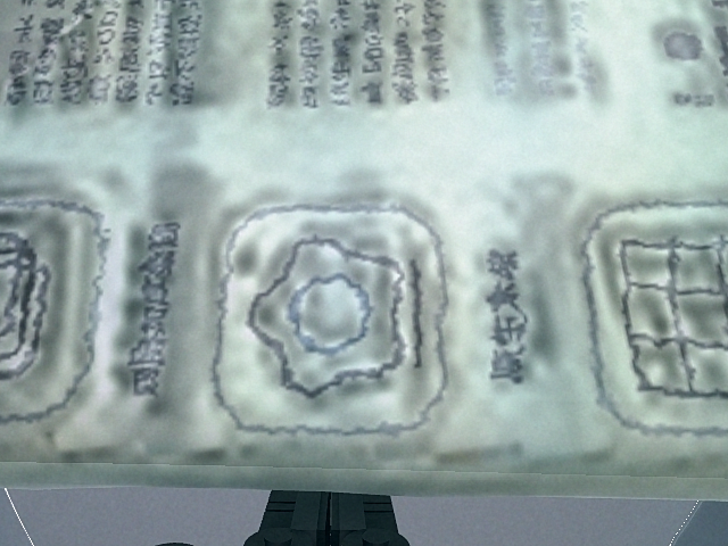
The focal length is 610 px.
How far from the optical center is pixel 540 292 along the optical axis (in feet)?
0.29

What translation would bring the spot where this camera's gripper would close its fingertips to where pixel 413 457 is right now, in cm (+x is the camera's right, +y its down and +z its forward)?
(1.5, -3.1, -5.9)

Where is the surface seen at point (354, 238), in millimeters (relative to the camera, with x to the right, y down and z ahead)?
(-1, -5, 92)

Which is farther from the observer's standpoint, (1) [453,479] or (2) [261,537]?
(2) [261,537]

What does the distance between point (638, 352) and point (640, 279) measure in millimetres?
11

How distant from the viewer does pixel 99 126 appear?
0.321 feet

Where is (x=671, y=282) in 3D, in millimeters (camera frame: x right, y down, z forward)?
(45, 1, 89)

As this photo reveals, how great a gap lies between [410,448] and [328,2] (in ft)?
0.24

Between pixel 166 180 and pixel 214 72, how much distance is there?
2.0cm

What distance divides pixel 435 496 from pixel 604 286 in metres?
0.04

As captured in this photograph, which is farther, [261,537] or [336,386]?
[261,537]

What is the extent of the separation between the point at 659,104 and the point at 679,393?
4.5cm

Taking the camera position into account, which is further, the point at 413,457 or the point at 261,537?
the point at 261,537

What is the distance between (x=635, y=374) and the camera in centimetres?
8.6

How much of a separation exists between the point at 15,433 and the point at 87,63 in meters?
0.06

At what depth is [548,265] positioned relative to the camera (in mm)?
90

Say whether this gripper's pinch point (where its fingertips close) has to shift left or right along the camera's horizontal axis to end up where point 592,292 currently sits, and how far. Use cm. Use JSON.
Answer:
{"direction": "right", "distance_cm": 4.1}

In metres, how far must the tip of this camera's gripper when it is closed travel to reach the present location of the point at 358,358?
0.07

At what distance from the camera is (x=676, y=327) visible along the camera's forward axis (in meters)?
0.09

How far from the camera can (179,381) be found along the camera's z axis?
0.285 feet

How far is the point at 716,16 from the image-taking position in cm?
10.1

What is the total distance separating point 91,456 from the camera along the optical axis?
8.7cm

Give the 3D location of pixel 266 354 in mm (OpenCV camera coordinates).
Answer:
(-14, 12, 88)

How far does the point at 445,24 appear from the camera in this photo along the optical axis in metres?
0.10
